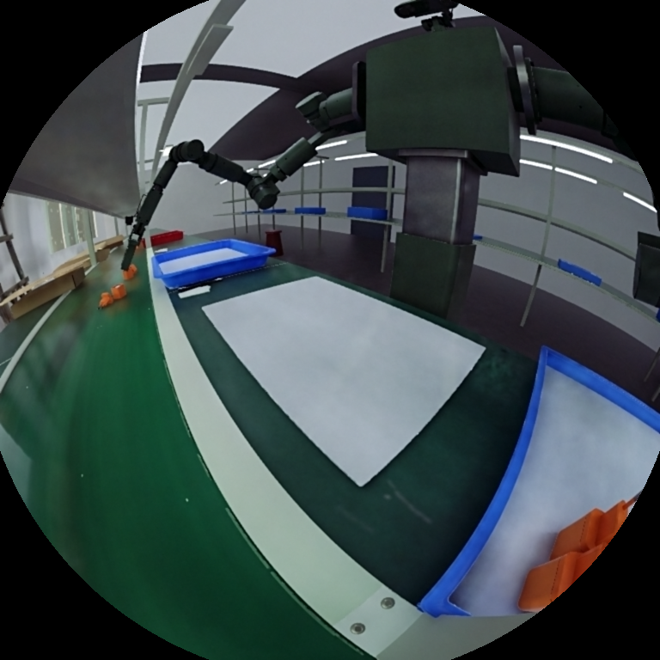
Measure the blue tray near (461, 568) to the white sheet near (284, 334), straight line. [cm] 31 cm
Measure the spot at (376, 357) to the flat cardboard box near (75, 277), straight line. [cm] 124 cm
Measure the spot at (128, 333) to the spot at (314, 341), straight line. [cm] 34 cm
